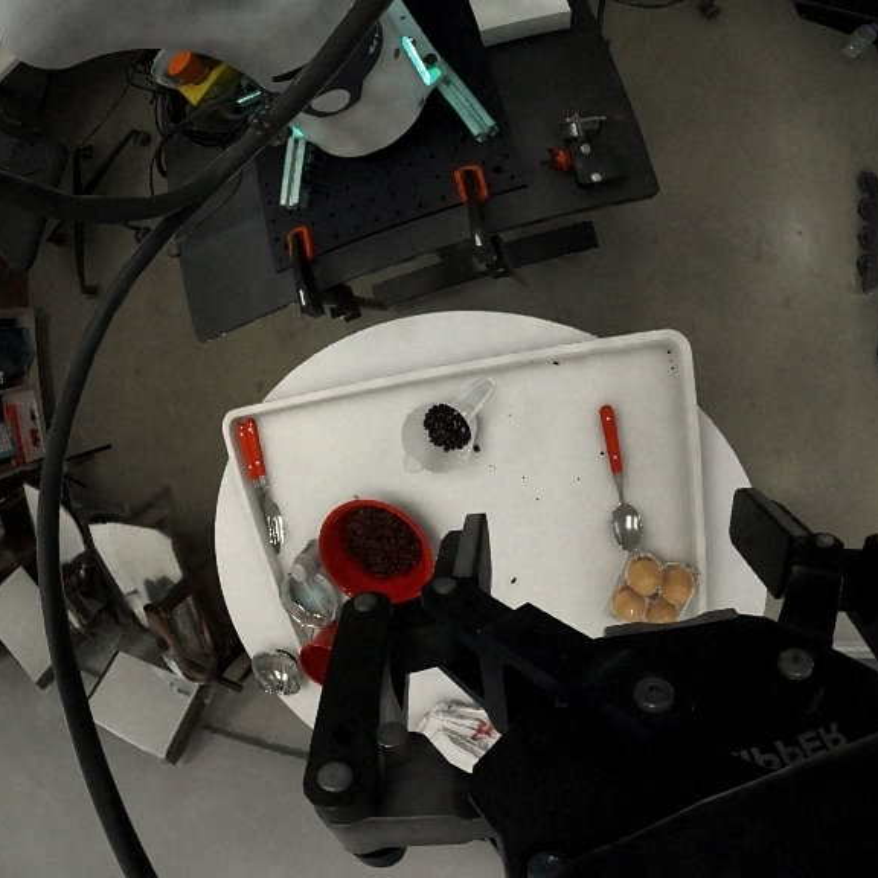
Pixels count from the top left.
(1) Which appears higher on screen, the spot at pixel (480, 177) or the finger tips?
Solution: In the picture, the spot at pixel (480, 177) appears higher than the finger tips.
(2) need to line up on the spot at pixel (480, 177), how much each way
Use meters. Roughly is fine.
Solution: Move the gripper 0.06 m to the left and 0.19 m up.
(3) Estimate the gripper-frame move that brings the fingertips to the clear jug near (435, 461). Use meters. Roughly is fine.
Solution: The fingertips will meet the clear jug near (435, 461) after a gripper-frame move of 0.12 m to the left, 0.13 m down and 0.38 m forward.
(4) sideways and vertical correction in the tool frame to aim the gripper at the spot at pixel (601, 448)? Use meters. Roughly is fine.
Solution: Aligning the claw with the spot at pixel (601, 448) in the gripper's frame takes 0.09 m to the right and 0.12 m down.
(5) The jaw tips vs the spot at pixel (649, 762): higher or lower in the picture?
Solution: In the picture, the jaw tips appear higher than the spot at pixel (649, 762).
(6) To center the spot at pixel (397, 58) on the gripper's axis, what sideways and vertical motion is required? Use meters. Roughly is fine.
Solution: Roughly 0.13 m to the left and 0.30 m up.
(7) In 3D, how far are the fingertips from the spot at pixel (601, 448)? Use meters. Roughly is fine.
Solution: Looks like 0.44 m.
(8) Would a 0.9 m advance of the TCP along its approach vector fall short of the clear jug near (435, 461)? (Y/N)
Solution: N
